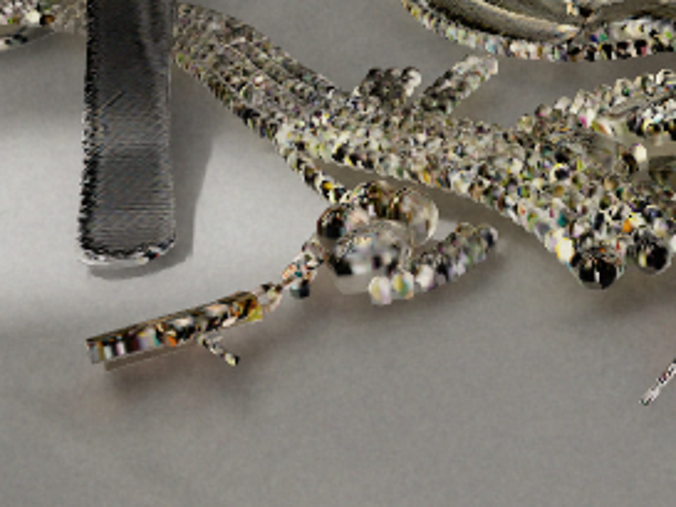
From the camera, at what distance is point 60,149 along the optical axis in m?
0.25

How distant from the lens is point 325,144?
225 mm

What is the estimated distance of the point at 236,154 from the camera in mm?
240

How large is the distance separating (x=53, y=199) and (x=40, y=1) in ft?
0.18

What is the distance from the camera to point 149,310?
0.694ft

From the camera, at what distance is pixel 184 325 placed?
0.634 ft

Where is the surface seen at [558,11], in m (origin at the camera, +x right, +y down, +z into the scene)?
(0.025, -0.027, 0.252)

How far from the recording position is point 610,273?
0.632 ft

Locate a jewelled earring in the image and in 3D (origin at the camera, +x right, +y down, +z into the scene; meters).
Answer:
(404, 218), at (0.006, -0.003, 0.207)

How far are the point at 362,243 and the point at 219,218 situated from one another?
0.096 ft

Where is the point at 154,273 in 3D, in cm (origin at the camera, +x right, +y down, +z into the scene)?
(-1.8, 0.2, 21.8)

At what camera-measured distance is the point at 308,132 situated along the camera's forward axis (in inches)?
9.05

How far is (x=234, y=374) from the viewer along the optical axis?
19.7 centimetres
